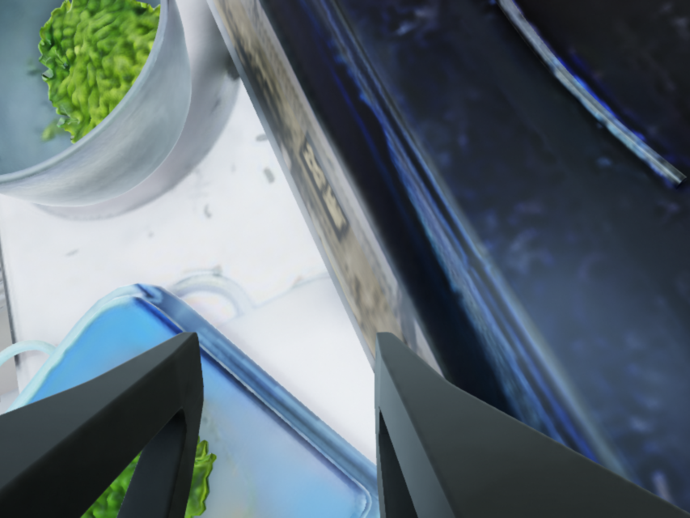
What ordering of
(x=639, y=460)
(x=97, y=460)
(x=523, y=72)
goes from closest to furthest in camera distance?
(x=97, y=460) < (x=639, y=460) < (x=523, y=72)

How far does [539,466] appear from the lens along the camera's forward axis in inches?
2.53

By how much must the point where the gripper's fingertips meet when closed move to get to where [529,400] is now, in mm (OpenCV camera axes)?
(61, 20, 68)

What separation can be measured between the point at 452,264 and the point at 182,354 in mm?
121

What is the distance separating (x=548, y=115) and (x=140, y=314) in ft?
0.707

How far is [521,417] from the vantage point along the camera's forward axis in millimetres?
198

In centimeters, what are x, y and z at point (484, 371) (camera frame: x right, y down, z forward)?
(4.0, 3.3, 20.7)

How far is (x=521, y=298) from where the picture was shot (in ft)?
0.670

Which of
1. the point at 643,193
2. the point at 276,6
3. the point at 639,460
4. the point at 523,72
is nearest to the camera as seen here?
the point at 639,460

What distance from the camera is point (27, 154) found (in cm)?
43.7

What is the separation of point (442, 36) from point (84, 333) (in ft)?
0.735

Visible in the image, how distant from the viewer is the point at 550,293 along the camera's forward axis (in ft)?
0.663

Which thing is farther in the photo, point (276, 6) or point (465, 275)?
point (276, 6)

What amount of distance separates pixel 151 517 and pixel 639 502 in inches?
2.92

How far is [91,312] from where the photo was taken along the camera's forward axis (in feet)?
1.205

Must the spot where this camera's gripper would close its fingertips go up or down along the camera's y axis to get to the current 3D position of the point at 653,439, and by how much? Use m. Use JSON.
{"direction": "down", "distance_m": 0.027}

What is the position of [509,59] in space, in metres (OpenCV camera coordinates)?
(0.054, -0.065, 0.234)

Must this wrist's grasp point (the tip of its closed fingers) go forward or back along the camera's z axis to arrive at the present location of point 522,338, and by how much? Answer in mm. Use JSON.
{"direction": "forward", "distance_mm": 72}

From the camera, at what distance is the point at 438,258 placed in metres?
0.221

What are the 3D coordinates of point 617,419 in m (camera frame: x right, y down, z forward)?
(0.071, 0.042, 0.185)

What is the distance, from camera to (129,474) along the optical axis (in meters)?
0.303

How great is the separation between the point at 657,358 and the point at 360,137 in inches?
4.69

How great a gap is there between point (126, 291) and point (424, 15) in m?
0.208

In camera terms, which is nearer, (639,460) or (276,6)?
(639,460)

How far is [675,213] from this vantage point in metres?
0.200

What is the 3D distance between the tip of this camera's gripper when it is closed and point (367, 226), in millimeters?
127

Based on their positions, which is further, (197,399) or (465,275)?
(465,275)
